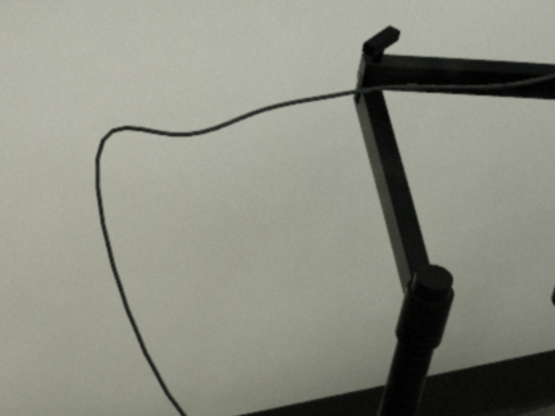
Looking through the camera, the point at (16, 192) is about 2.8 meters away.
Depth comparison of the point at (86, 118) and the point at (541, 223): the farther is the point at (541, 223).
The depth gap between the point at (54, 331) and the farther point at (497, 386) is 0.5 meters.
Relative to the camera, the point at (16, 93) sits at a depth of 2.7 meters.
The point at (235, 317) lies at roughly 3.1 meters from the camera.
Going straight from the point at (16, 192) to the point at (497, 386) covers 0.9 meters.
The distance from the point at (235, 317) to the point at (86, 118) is 0.4 meters.
